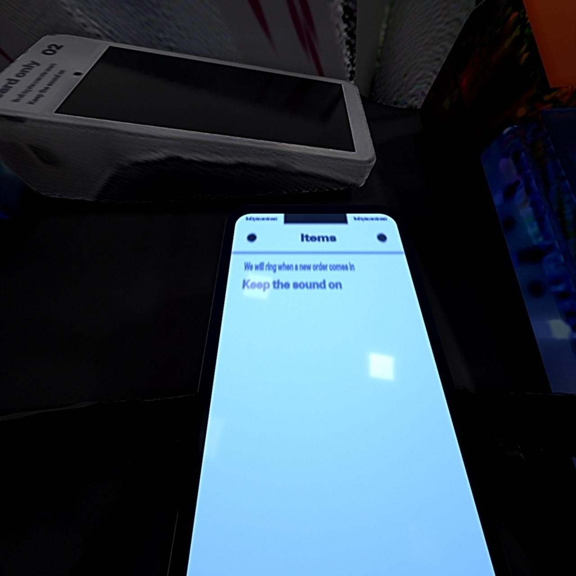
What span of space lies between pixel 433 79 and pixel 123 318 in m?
0.225

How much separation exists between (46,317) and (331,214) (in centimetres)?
13.2

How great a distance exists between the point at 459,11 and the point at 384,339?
175 mm

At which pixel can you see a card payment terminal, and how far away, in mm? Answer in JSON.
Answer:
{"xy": [58, 107], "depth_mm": 86}

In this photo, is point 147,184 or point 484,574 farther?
point 147,184

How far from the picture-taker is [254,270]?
0.075m

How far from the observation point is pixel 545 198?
6.6 cm

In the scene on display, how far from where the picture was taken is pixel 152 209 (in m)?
0.121

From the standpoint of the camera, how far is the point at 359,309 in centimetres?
6.9

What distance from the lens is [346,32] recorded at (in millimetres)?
115

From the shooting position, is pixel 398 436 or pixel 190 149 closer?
pixel 398 436

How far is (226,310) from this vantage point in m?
0.069

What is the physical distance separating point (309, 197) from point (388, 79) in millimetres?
108

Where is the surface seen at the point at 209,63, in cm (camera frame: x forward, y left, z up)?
(11.6, 4.2, 12.0)

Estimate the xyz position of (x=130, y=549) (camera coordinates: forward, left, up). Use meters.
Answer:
(0.037, 0.027, -0.045)

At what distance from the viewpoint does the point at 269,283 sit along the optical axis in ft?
0.240

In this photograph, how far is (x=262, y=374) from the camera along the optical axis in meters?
0.061

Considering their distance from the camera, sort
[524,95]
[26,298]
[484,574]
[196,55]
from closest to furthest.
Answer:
1. [484,574]
2. [524,95]
3. [26,298]
4. [196,55]
